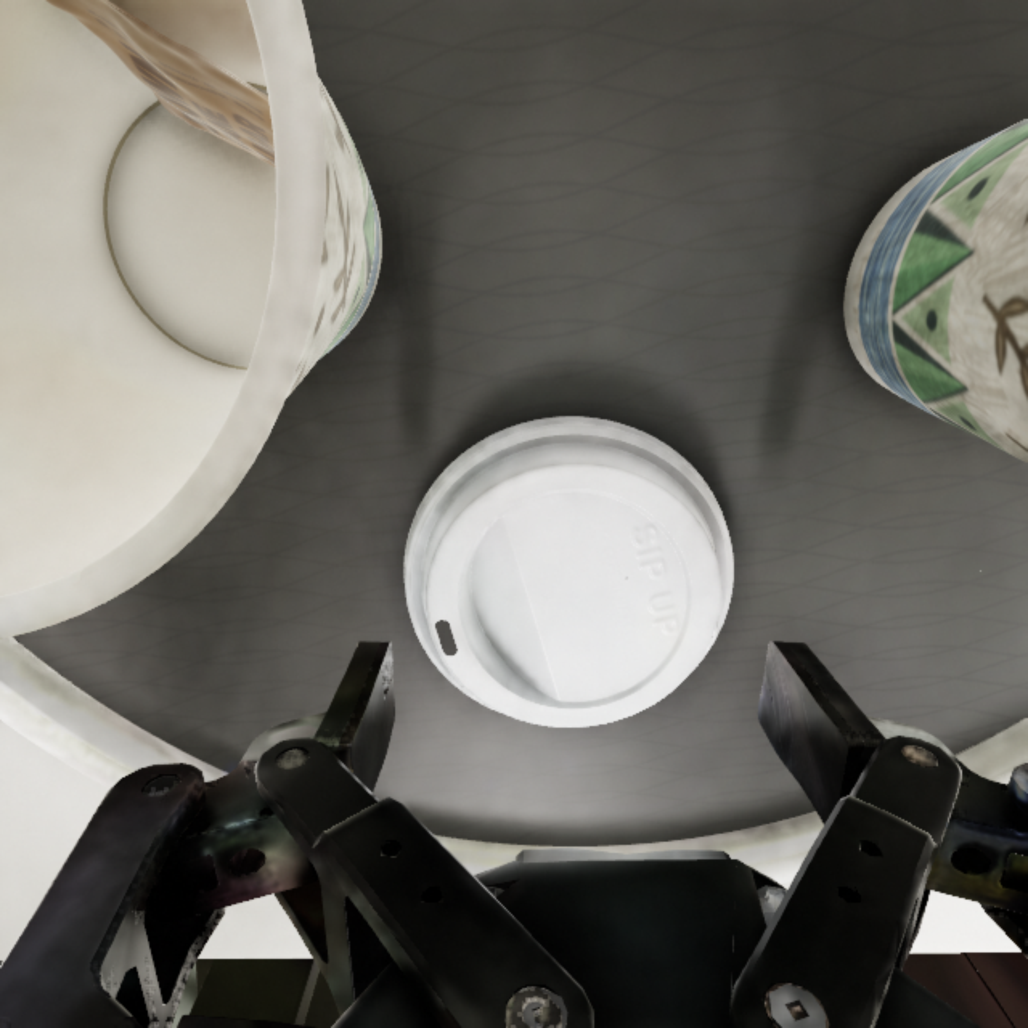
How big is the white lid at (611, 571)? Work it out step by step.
Actual size ≈ 8.9 cm
Opposite edges: (403, 571), (734, 571)
Size in pixels = 734 − 403 = 331 px
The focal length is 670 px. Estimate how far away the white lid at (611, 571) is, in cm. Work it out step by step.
Depth = focal length × actual size / size in pixels = 670 × 8.9 / 331 = 18.0 cm
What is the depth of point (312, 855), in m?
0.09
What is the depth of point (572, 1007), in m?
0.07
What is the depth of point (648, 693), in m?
0.18
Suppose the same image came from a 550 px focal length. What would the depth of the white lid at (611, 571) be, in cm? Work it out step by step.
Depth = focal length × actual size / size in pixels = 550 × 8.9 / 331 = 14.8 cm
